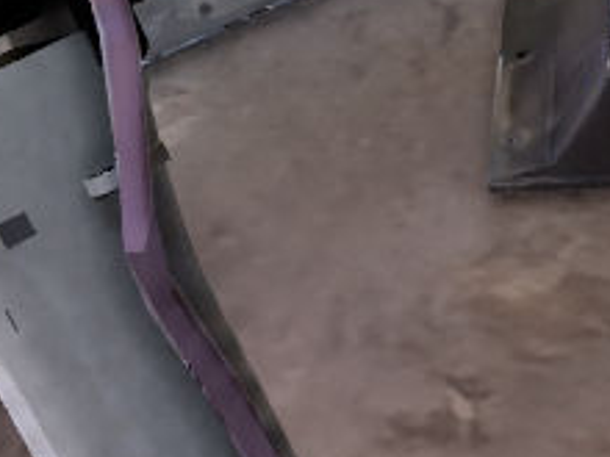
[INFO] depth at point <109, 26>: 10.5 inches
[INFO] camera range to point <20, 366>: 11.2 inches
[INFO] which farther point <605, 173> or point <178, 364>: point <605, 173>
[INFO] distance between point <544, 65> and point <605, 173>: 4.0 inches
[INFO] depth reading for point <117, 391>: 11.3 inches
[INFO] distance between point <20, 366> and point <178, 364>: 1.3 inches
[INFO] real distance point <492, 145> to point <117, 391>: 19.6 inches
